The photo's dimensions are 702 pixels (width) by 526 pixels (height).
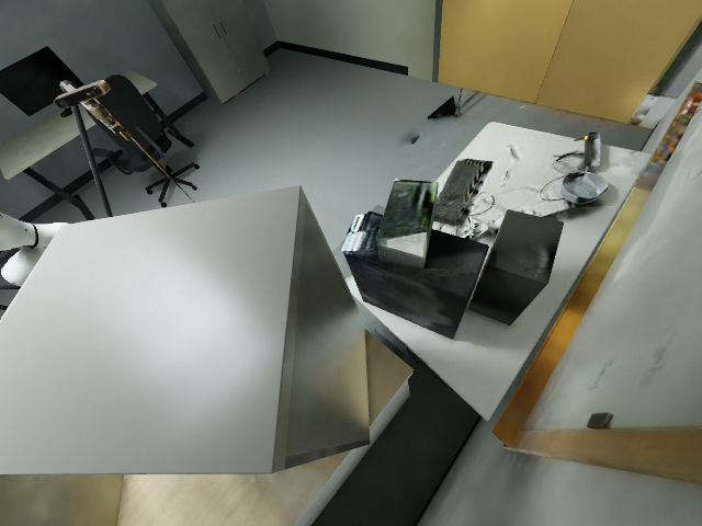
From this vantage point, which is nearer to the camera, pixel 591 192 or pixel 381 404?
pixel 381 404

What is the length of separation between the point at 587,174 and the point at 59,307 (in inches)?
70.80

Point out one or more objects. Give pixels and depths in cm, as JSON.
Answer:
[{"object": "large black box", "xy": [444, 292], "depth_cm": 78.0}, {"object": "light grey drawer cabinet", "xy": [262, 382], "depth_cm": 30.7}, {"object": "bowl", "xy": [579, 191], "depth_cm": 130.6}, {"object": "keyboard", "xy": [456, 184], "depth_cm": 145.6}]

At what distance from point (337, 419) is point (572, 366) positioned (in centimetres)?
60.1

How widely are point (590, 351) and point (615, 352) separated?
0.423 ft

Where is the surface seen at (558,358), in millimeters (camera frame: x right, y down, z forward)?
(605, 279, 821)

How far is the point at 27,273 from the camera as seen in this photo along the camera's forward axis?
0.946 m

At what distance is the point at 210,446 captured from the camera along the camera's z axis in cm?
28.5

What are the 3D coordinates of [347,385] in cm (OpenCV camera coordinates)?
(-0.8, 27.0, 62.2)

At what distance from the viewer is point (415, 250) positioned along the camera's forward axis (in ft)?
2.462

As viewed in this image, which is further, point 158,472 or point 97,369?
point 97,369

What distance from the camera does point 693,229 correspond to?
0.547m

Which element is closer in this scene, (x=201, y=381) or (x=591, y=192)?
(x=201, y=381)

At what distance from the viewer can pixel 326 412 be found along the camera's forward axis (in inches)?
17.70

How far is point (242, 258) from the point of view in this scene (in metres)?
0.402

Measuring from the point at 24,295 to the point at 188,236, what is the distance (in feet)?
0.923

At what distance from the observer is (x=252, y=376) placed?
0.313 m

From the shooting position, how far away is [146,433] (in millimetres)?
304
